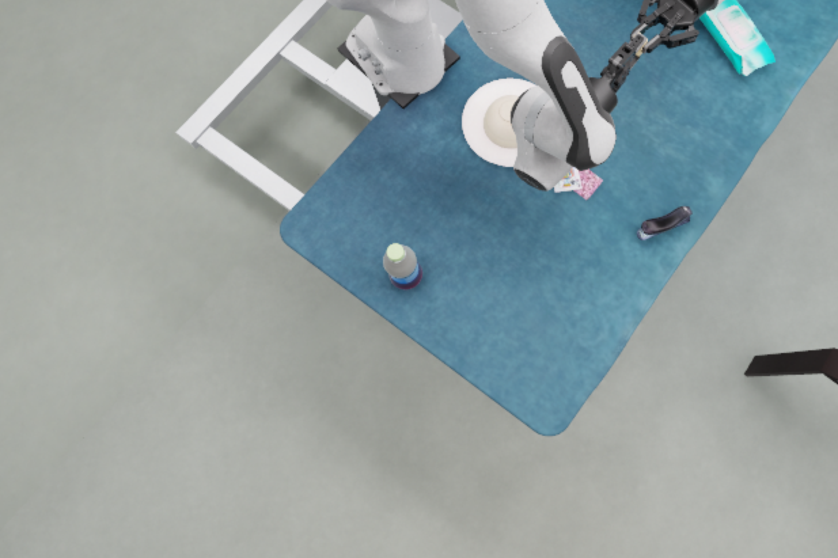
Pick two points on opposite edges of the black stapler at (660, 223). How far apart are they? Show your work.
Physical span ≈ 11.5 cm
Edge pixels: (637, 233), (691, 211)
Span in the image = √((691 − 637)² + (233 − 211)²) = 58 px
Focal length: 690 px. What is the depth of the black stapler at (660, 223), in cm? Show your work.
Distance from the camera = focal length × physical span ÷ span in the image = 690 × 11.5 ÷ 58 = 136.8 cm
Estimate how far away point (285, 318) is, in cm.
205.3
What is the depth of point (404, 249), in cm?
122.2
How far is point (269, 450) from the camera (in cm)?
194.7
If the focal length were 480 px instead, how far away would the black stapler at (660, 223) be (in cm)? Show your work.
Distance from the camera = focal length × physical span ÷ span in the image = 480 × 11.5 ÷ 58 = 95.2 cm
